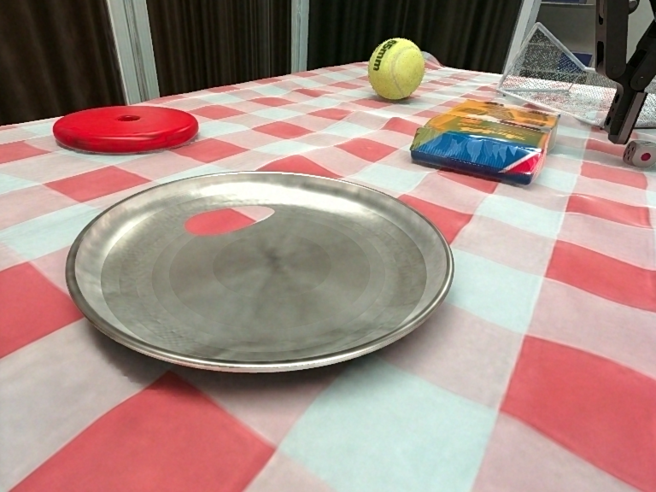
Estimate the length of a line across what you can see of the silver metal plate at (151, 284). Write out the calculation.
True span ≈ 12.9 cm
Opposite edges: (64, 271), (454, 271)
Apparent span = 454 - 64 = 390 px
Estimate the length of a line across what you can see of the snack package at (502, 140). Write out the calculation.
True span ≈ 8.9 cm
Opposite edges: (423, 125), (549, 150)
Apparent span = √((549 - 423)² + (150 - 125)²) = 128 px
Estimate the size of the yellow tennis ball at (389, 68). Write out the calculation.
True span ≈ 6.4 cm
Opposite edges: (368, 68), (424, 68)
Apparent span = 424 - 368 = 56 px
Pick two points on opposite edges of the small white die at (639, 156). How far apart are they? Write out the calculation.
True span ≈ 2.1 cm
Opposite edges: (639, 140), (639, 167)
Apparent span = 167 - 140 = 27 px
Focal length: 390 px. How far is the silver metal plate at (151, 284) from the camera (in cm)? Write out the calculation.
Distance = focal length × true span / apparent span = 390 × 12.9 / 390 = 12.9 cm
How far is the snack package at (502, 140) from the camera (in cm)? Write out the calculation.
Distance = focal length × true span / apparent span = 390 × 8.9 / 128 = 27.1 cm
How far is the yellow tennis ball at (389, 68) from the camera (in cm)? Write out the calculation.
Distance = focal length × true span / apparent span = 390 × 6.4 / 56 = 44.6 cm
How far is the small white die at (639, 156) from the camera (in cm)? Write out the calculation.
Distance = focal length × true span / apparent span = 390 × 2.1 / 27 = 30.3 cm
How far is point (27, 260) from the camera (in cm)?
14.7
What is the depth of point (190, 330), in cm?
12.3
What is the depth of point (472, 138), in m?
0.260
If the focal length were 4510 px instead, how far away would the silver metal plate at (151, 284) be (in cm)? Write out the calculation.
Distance = focal length × true span / apparent span = 4510 × 12.9 / 390 = 149.2 cm
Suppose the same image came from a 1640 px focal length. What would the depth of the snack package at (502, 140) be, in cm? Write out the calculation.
Distance = focal length × true span / apparent span = 1640 × 8.9 / 128 = 114.0 cm
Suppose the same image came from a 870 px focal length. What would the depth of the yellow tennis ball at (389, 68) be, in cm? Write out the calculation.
Distance = focal length × true span / apparent span = 870 × 6.4 / 56 = 99.4 cm
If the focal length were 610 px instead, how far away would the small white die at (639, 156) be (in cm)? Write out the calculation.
Distance = focal length × true span / apparent span = 610 × 2.1 / 27 = 47.4 cm
